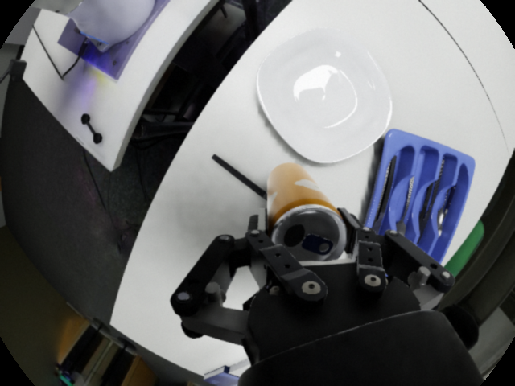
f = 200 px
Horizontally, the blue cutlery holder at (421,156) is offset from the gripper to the right.
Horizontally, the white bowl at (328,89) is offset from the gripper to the right.
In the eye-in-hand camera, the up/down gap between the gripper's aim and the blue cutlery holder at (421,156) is 4.1 cm up.
